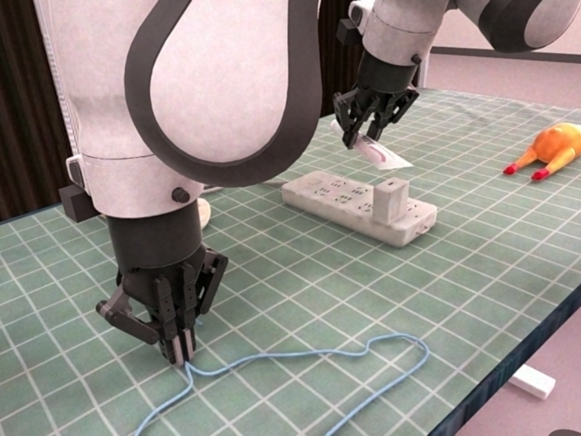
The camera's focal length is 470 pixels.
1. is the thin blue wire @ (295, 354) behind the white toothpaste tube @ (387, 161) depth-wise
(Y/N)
N
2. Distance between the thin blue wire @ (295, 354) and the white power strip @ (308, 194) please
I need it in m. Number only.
0.32
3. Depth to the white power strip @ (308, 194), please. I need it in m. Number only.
0.73
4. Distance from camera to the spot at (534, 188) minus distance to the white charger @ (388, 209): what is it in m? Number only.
0.16
